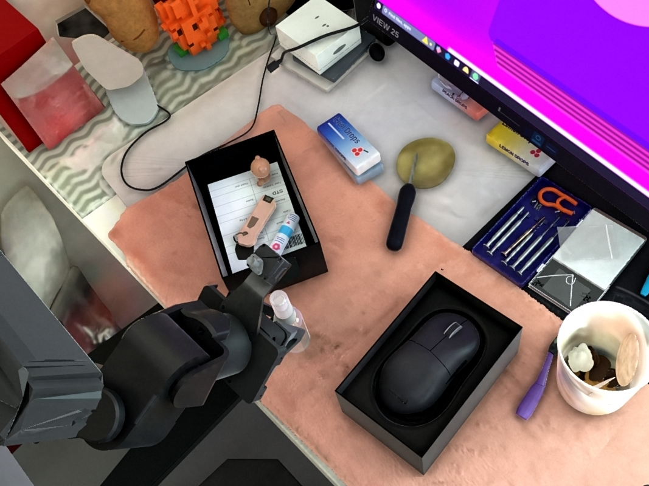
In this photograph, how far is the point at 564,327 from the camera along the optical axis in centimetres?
77.0

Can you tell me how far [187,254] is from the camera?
38.54 inches

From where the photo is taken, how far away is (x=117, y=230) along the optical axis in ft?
3.317

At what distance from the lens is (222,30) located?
3.774ft

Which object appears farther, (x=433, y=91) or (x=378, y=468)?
(x=433, y=91)

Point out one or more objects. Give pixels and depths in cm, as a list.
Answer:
- purple handle (521,409): 81.9 cm
- phone stand (133,109): 110.9 cm
- hinged plastic case (568,290): 88.2 cm
- frosted plastic cup (583,337): 82.5 cm

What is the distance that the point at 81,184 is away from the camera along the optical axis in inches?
41.77

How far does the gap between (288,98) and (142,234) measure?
27.3cm

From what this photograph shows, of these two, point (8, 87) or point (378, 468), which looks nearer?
point (378, 468)

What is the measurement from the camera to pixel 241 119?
1.079m

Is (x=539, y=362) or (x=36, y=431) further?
(x=539, y=362)

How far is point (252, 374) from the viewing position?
71.6 cm

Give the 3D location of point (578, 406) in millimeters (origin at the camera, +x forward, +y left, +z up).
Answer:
(805, -257, -166)

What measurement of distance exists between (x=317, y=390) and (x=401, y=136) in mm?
356

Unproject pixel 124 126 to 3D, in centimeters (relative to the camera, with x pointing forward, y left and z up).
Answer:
(110.3, 27.8, 16.3)

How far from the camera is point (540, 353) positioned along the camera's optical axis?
2.805 feet

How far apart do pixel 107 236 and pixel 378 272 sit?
0.353m

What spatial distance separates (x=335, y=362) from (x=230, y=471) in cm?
54.4
